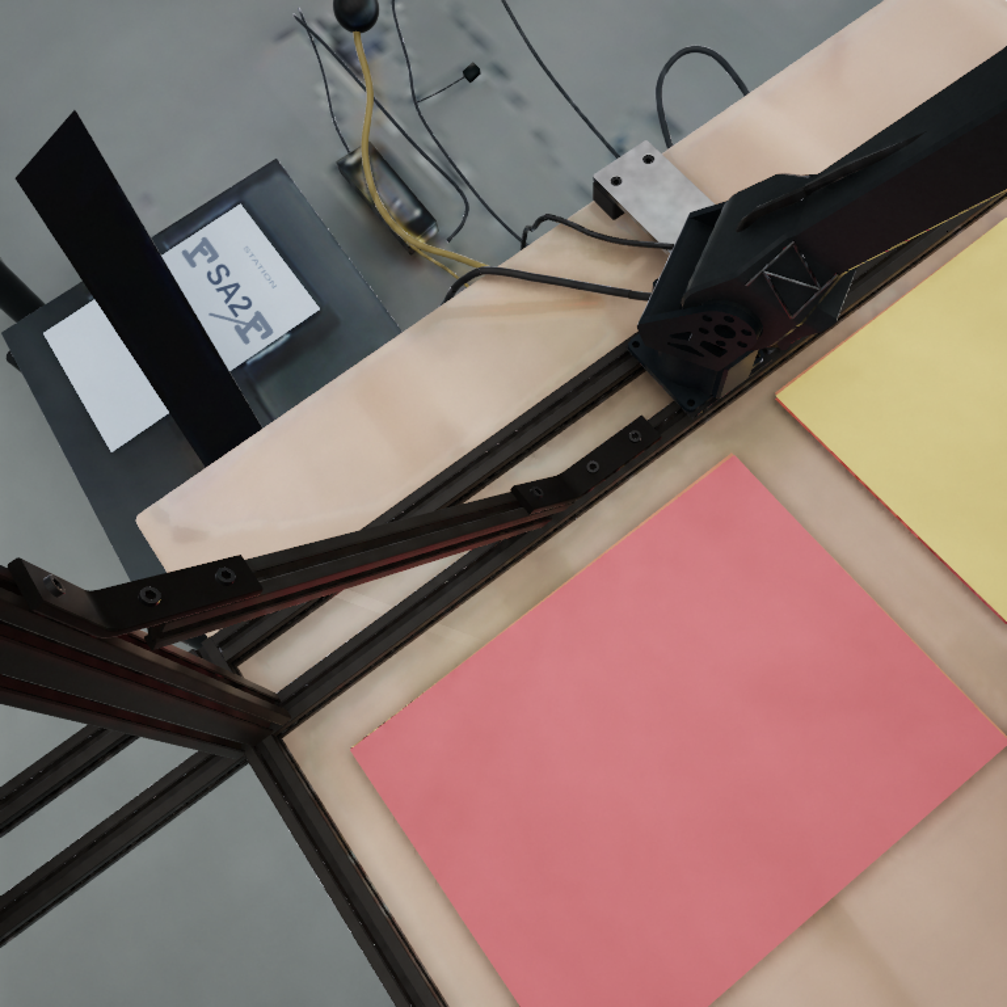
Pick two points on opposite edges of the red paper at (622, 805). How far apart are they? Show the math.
Physical span ≈ 30.5 cm
Edge pixels: (466, 925), (881, 607)
Span in pixels = sqrt((881 - 466)^2 + (925 - 607)^2) = 523 px
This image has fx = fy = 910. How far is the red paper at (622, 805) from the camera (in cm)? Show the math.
Depth = focal length * physical span / span in pixels = 910 * 30.5 / 523 = 53.1 cm
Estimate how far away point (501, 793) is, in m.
0.529
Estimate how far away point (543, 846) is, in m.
0.517
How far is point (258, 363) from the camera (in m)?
1.353
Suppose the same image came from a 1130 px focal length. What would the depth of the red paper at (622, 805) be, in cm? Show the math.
Depth = focal length * physical span / span in pixels = 1130 * 30.5 / 523 = 65.9 cm
